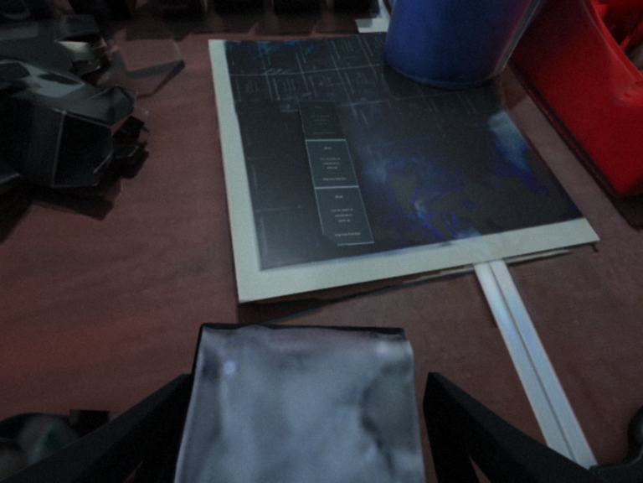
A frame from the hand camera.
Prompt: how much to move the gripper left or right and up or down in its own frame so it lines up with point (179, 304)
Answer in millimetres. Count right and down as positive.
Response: (-71, +16)

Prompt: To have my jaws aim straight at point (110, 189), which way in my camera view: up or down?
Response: up

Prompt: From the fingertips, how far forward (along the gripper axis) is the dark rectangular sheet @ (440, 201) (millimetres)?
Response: 131

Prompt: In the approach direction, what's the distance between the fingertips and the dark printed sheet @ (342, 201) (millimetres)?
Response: 122

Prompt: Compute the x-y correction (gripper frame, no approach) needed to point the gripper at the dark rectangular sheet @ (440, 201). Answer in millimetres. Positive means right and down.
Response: (+80, -26)

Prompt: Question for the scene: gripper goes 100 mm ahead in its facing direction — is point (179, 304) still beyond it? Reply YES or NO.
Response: NO

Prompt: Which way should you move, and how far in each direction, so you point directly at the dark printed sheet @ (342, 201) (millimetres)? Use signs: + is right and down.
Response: (+16, -29)

